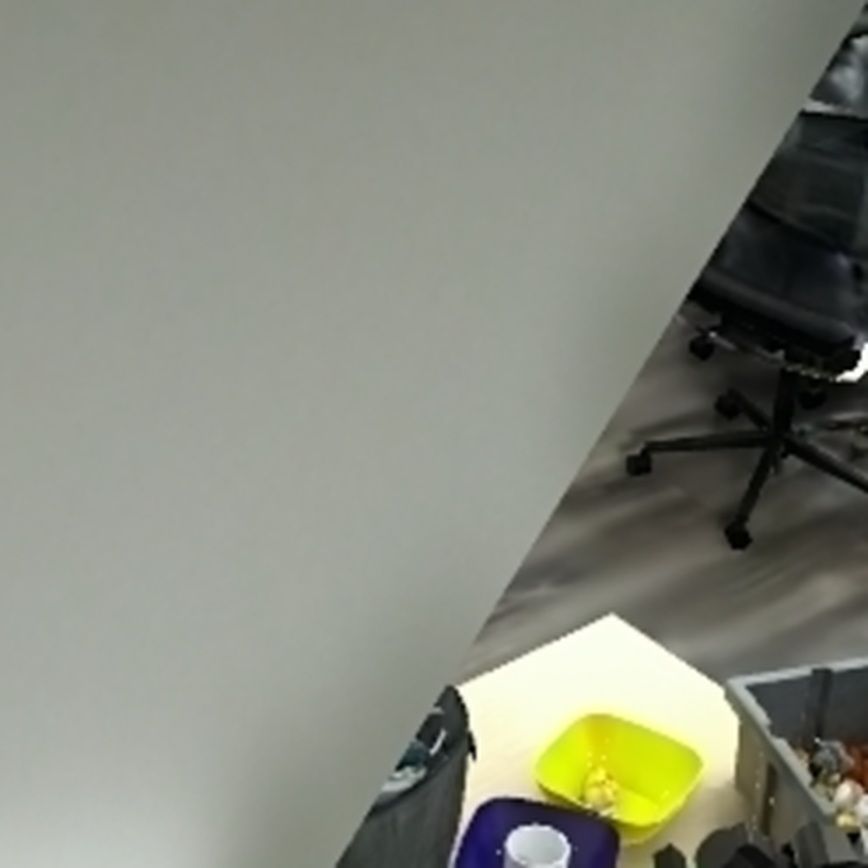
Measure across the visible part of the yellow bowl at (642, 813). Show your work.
Actual size ~ 18.9 cm
Edge pixels: (554, 738), (678, 806)
Size in the image = sqrt((678 - 554)**2 + (806 - 738)**2) = 141 px
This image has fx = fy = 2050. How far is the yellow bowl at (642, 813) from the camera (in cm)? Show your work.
Distance = focal length * actual size / size in the image = 2050 * 18.9 / 141 = 274.8 cm
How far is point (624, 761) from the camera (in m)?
2.801
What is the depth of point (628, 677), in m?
3.012
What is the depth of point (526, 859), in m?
2.610
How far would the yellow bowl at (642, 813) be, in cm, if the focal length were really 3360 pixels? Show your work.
Distance = focal length * actual size / size in the image = 3360 * 18.9 / 141 = 450.4 cm
